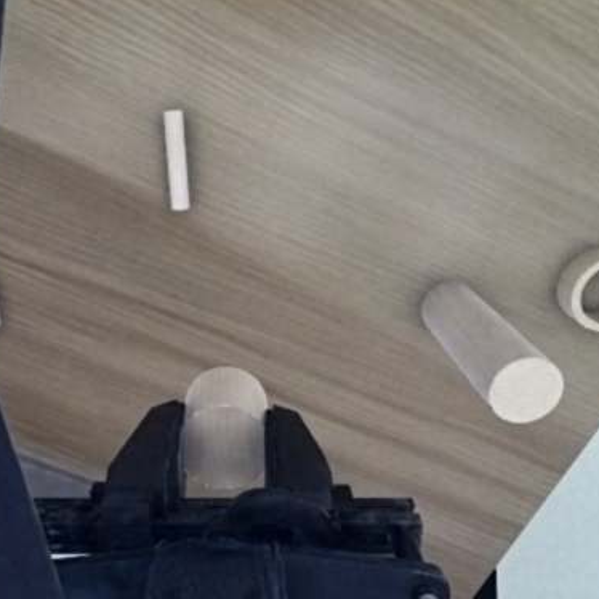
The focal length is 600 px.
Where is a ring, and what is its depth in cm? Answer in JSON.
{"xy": [569, 293], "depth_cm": 30.8}
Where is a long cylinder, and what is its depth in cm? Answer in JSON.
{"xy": [535, 380], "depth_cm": 23.6}
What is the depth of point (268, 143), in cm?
29.5
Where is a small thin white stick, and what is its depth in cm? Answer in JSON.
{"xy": [176, 165], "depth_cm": 28.9}
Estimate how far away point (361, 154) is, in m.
0.297
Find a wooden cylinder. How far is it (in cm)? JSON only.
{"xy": [231, 394], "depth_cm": 18.8}
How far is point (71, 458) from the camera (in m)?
0.353
